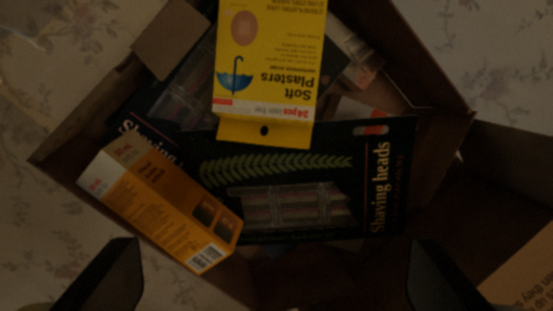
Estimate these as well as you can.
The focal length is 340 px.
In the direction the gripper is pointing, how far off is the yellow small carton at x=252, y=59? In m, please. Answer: 0.155 m
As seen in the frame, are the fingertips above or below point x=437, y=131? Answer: below
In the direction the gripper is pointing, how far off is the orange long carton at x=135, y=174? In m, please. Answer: 0.139 m
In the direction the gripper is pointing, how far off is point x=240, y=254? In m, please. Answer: 0.259 m
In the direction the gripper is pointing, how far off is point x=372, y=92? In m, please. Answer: 0.282 m
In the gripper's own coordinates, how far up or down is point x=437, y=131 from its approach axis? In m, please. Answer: 0.013 m down
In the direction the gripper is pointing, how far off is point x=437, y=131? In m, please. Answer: 0.230 m
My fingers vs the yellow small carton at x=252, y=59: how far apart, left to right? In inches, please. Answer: 0.7 in to the left
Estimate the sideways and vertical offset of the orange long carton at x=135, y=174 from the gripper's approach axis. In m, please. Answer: 0.108 m to the left and 0.026 m down
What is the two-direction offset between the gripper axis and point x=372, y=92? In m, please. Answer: 0.110 m to the right and 0.021 m up
